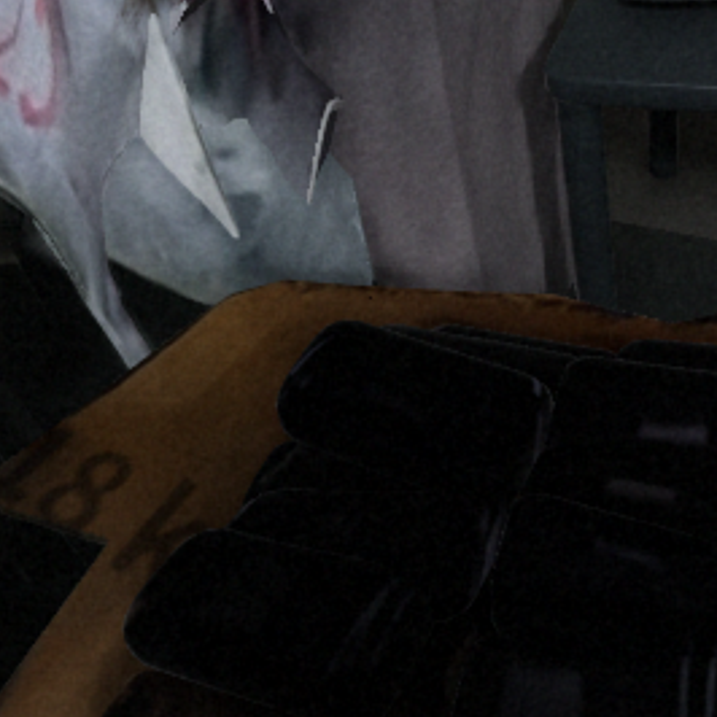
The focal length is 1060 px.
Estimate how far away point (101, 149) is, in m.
0.520
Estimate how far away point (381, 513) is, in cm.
29.3
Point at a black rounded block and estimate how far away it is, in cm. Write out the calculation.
Pixel: (327, 618)
Edge pixels: (252, 700), (303, 547)
Span in pixels = sqrt((303 - 252)^2 + (700 - 547)^2) = 161 px
Actual span: about 4.0 cm
Distance = focal length * actual span / span in pixels = 1060 * 4.0 / 161 = 26.3 cm
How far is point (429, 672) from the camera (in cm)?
28.0
